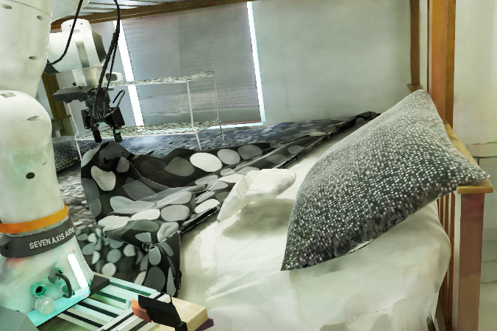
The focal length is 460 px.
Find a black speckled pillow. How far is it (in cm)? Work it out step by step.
Position in the image: (379, 174)
Edges: (288, 226), (448, 136)
Apparent size = √((448 − 288)² + (226 − 136)²) = 184 px
Physical size ≈ 40.7 cm
Distance = focal length × physical size / apparent size = 460 × 40.7 / 184 = 101.8 cm
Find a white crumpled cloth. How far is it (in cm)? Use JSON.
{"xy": [270, 185], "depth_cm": 115.2}
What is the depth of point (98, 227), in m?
1.289
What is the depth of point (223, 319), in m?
1.121
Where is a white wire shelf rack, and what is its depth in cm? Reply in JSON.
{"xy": [165, 125], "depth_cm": 196.6}
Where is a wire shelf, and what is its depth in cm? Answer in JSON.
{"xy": [168, 81], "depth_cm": 168.7}
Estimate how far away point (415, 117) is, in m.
1.107
